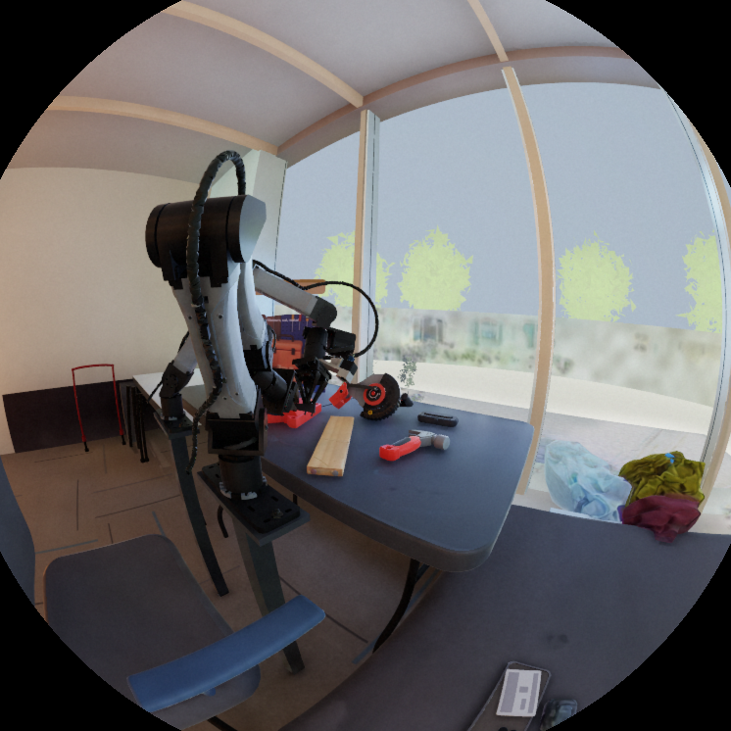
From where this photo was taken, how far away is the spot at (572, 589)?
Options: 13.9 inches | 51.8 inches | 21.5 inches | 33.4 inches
13.9 inches
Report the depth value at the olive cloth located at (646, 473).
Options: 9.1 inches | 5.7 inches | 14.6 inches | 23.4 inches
23.4 inches
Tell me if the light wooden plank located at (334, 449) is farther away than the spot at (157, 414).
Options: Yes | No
No
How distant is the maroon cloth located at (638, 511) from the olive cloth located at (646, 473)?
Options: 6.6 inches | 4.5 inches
6.6 inches
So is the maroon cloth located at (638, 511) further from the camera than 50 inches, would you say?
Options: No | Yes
No
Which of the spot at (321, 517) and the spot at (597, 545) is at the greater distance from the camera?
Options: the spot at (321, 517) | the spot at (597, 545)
the spot at (321, 517)
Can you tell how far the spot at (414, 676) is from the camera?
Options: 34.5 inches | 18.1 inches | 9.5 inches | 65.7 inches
9.5 inches
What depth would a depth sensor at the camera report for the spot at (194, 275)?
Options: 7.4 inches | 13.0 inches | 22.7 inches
7.4 inches
